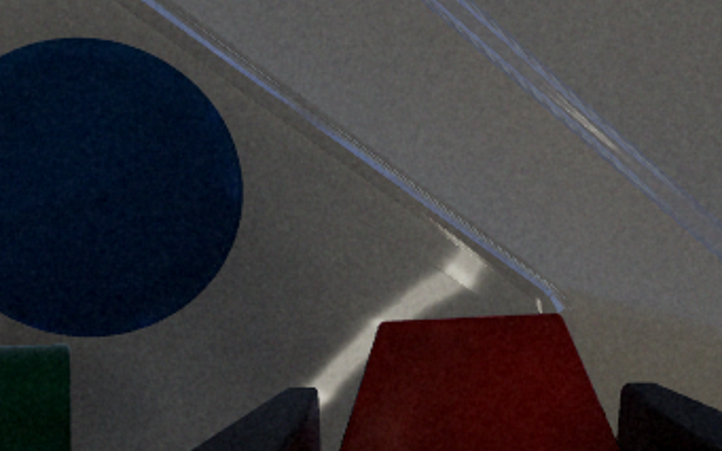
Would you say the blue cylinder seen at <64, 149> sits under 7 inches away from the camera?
Yes.
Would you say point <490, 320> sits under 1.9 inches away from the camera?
No.
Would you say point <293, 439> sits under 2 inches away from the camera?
No.
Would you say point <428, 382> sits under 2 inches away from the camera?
No.
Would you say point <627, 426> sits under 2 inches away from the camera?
No.
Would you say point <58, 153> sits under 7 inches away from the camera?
Yes.
